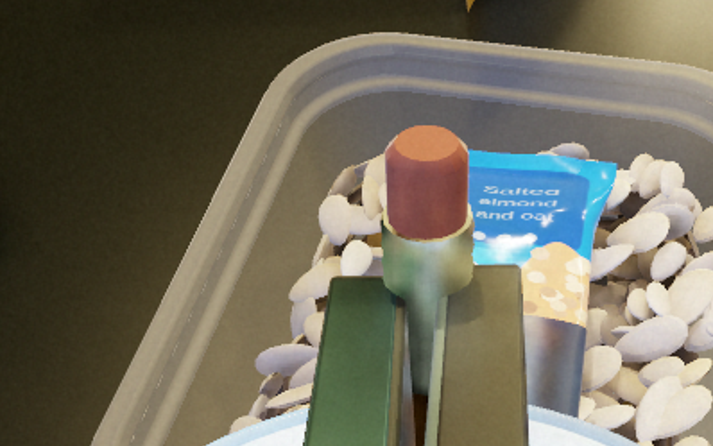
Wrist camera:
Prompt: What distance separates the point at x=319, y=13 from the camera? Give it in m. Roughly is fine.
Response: About 0.48 m

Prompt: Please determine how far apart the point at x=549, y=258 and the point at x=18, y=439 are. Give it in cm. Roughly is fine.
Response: About 17 cm

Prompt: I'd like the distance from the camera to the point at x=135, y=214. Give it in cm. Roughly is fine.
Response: About 41 cm

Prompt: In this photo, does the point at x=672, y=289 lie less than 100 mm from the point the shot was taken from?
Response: Nope

